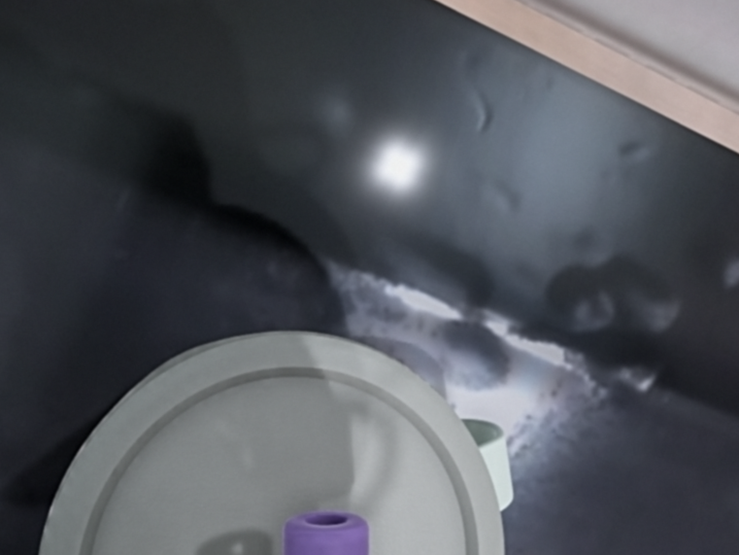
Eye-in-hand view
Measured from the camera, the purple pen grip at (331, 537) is 9.9 cm away.
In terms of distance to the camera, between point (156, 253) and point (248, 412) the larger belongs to point (156, 253).
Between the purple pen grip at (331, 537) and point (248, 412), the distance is 3.9 cm.
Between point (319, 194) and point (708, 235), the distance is 15.7 cm.
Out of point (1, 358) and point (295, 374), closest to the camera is point (295, 374).
